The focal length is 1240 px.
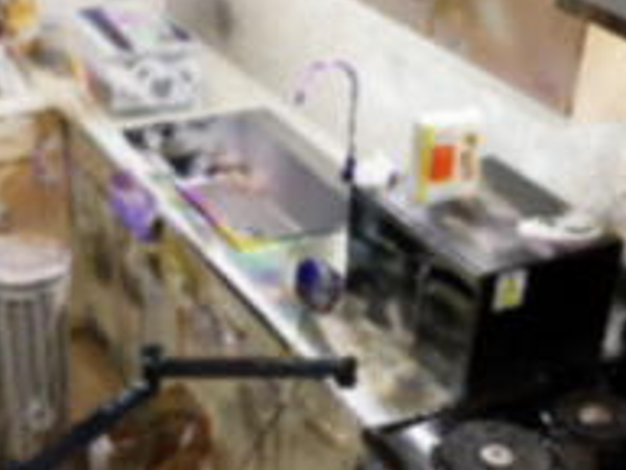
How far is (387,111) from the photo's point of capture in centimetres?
318.5

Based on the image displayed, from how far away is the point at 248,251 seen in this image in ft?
9.32

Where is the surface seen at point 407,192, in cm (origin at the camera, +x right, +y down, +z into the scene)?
(18.6, -8.1, 250.0)

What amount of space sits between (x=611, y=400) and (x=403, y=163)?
105.1 centimetres

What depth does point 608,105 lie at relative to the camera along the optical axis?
212.3cm

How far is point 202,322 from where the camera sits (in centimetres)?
299.4

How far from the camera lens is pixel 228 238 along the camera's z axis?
2.89 metres

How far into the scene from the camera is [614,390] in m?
2.34

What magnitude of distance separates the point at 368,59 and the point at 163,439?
1.09 meters

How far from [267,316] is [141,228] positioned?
0.60 meters

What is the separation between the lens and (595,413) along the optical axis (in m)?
2.25

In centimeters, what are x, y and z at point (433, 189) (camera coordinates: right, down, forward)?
(23.4, -8.6, 246.1)

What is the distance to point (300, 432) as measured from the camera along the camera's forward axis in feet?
8.58
